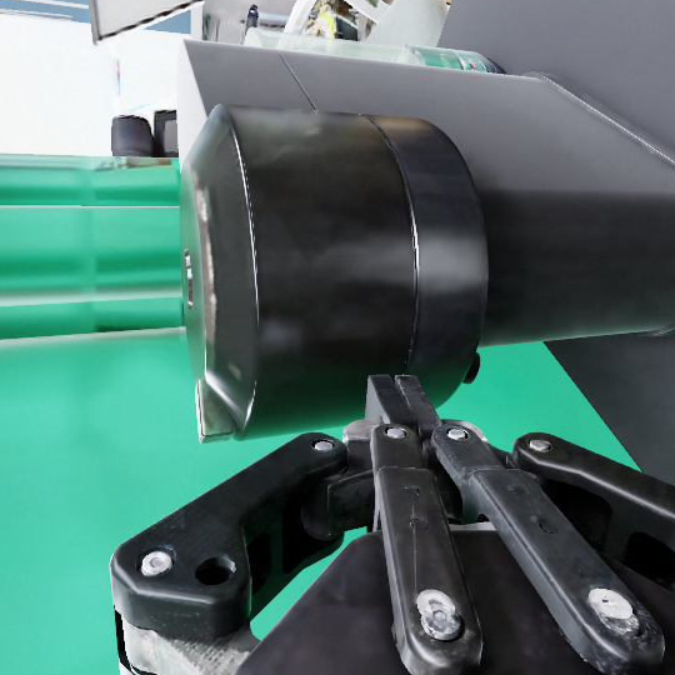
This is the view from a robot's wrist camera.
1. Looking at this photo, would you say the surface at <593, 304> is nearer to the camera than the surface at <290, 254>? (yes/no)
No.
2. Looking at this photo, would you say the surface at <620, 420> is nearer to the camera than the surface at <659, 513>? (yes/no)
No.
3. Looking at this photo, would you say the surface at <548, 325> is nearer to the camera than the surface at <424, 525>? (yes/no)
No.
